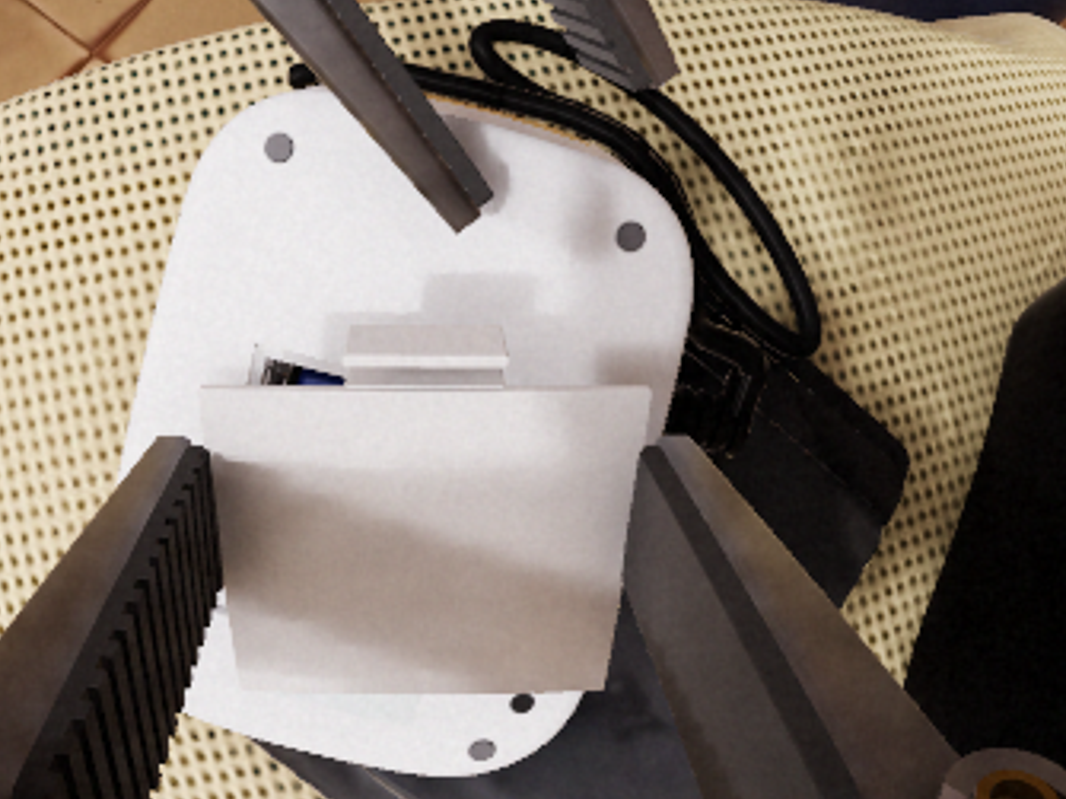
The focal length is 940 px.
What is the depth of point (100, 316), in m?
0.218
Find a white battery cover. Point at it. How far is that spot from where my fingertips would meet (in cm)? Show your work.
Where the fingertips would meet: at (423, 503), depth ~ 12.1 cm
White battery cover: at (443, 587), depth ~ 12.1 cm
Forward = object depth - fingertip depth = 12.1 - 12.1 = 0.0 cm
Right of the fingertips ~ 0.3 cm
Down from the fingertips ~ 1.2 cm
Total distance = sqrt(forward**2 + right**2 + down**2) = sqrt(0.0**2 + 0.3**2 + 1.2**2) = 1.2 cm
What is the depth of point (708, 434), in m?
0.173
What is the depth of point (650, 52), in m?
0.124
